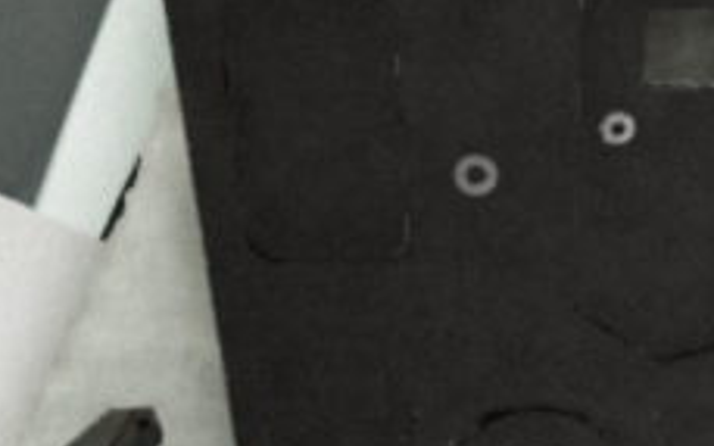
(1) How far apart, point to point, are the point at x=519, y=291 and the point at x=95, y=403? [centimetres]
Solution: 5.7
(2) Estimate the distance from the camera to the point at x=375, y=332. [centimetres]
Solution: 10.6
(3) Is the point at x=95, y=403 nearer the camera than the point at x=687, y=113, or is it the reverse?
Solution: point at x=687, y=113
